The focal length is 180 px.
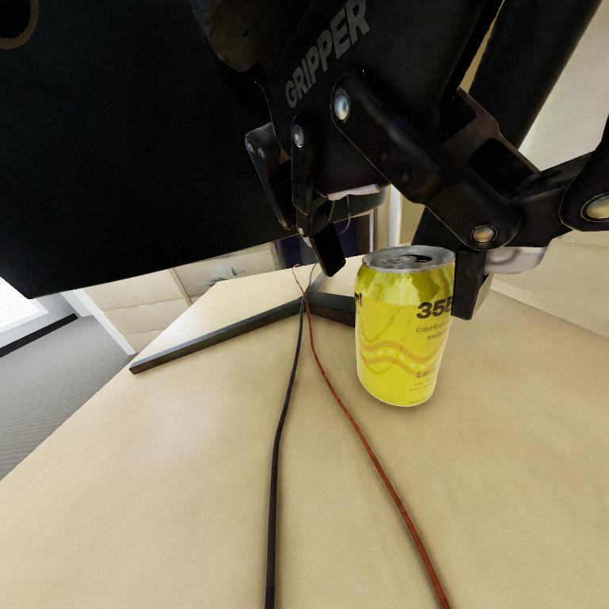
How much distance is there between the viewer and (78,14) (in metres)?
0.14

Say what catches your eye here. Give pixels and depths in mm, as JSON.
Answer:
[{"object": "yellow drink can", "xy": [400, 284], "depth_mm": 101}, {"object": "keyboard cable", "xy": [271, 570], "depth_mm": 90}, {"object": "red mouse cable", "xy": [436, 581], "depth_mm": 82}]

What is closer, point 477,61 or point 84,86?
point 84,86

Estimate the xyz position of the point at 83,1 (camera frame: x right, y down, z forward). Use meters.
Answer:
(-0.171, -0.234, 0.138)

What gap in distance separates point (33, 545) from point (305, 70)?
307 mm

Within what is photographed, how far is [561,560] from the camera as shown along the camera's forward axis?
0.08m

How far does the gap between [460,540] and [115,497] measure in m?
0.23

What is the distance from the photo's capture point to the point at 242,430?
16.0 centimetres

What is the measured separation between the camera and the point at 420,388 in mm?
135

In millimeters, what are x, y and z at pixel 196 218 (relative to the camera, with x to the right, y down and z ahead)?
(-141, -112, 233)

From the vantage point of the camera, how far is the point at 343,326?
266mm

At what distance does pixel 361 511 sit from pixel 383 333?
10.7 centimetres

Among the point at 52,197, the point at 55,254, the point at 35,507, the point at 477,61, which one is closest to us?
the point at 35,507

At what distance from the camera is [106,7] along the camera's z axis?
143 millimetres

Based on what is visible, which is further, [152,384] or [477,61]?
[477,61]

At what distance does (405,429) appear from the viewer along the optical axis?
0.457 feet

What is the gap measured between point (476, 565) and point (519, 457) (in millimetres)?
68

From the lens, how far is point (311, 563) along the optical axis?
9.5cm
